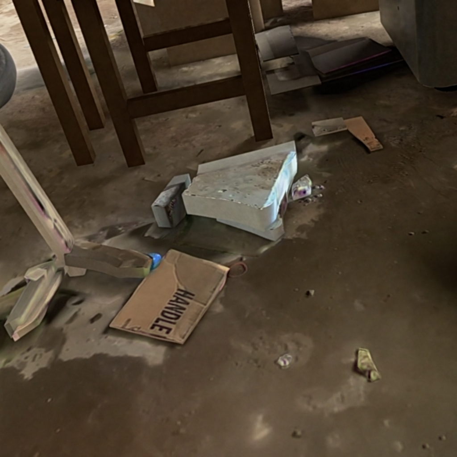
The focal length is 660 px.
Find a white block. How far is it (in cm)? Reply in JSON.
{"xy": [264, 183], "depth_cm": 119.6}
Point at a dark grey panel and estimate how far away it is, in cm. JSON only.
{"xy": [375, 49], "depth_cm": 169.8}
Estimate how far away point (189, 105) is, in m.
1.435
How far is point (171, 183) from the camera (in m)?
1.292
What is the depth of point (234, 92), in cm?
142.0
